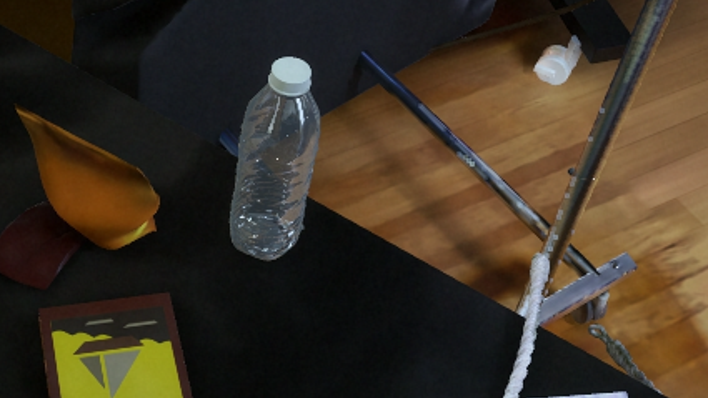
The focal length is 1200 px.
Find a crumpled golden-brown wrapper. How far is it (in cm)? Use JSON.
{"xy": [92, 194], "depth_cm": 98.0}
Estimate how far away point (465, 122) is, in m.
1.802
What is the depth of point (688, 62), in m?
1.935
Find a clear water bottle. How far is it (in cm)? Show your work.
Position in the image: (274, 117)
Edges: (238, 151), (314, 164)
Size in pixels = sqrt((314 - 238)^2 + (164 - 151)^2) = 77 px
Real size ≈ 6.2 cm
Distance from the camera = focal length * real size / size in pixels = 1200 * 6.2 / 77 = 96.6 cm
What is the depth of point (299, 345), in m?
0.986
